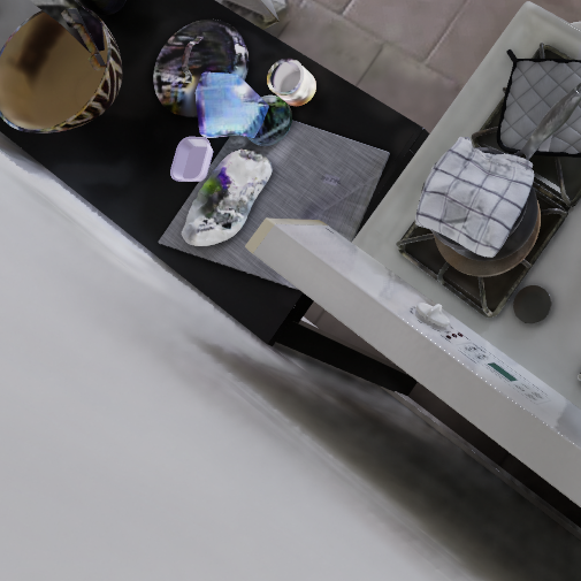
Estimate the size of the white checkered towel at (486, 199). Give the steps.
True size ≈ 15.1 cm
Edges: (430, 172), (518, 215)
Apparent size = √((518 - 430)² + (215 - 172)²) = 98 px
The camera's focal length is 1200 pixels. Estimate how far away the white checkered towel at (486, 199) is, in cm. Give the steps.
Depth = focal length · true size / apparent size = 1200 · 15.1 / 98 = 184.9 cm
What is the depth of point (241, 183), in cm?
235.2
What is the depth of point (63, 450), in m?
0.981
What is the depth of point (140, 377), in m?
1.388
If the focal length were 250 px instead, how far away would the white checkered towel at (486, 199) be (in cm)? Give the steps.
Depth = focal length · true size / apparent size = 250 · 15.1 / 98 = 38.5 cm
